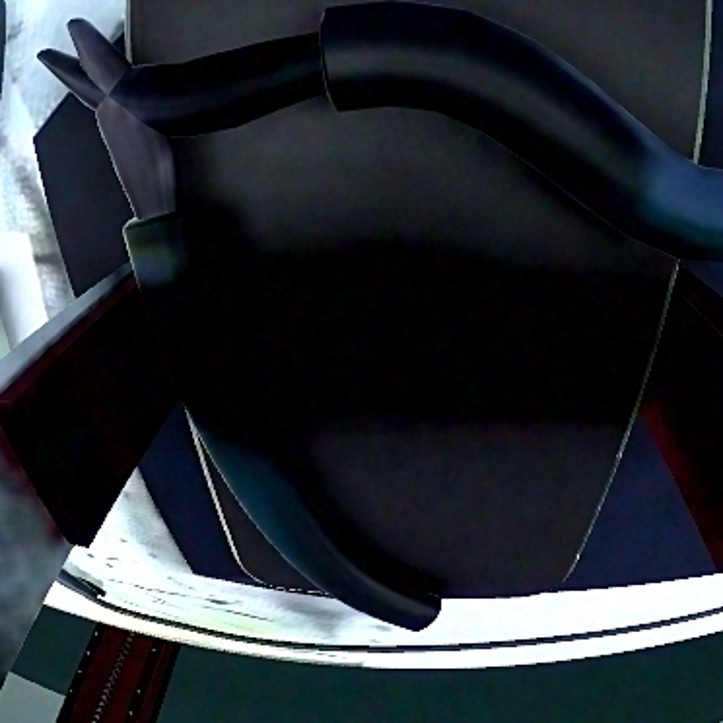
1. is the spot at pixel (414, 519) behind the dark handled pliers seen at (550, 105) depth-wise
Yes.
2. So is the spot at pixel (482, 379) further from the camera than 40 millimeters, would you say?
Yes.
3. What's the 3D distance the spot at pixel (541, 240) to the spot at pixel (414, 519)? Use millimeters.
About 58 millimeters, straight-line.
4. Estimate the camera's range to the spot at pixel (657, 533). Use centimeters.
Somewhere near 15.4 centimeters.
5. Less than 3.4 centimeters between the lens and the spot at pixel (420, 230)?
No.
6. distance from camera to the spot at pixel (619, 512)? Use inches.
The spot at pixel (619, 512) sits about 5.8 inches away.
